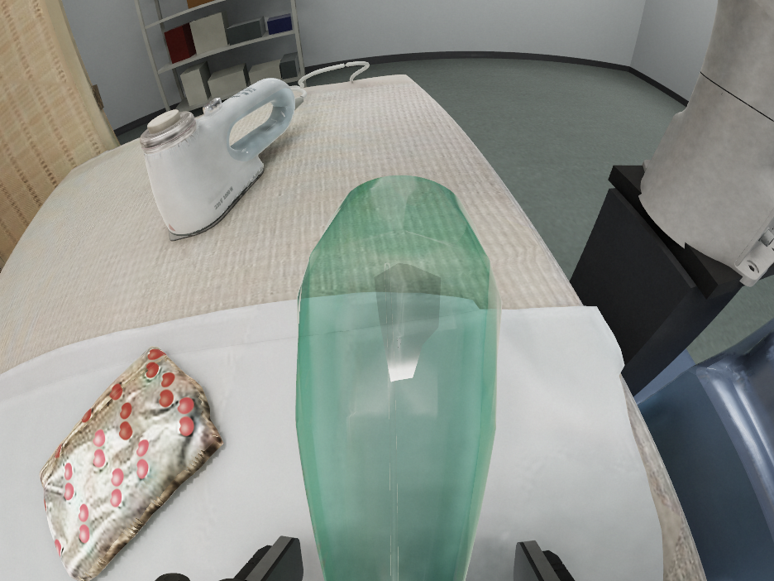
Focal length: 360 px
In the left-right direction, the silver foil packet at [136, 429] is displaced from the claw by 6 in left.
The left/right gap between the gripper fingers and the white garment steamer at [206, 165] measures 7 in left.
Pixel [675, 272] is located 12 in from the end effector's fingertips.
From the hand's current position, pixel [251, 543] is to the left.
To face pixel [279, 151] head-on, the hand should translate 6 in left and 12 in up.
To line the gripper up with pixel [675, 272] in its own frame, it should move 9 in right and 6 in up.
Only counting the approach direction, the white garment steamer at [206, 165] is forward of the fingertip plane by 4 in.
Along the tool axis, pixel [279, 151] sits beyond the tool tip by 8 in.
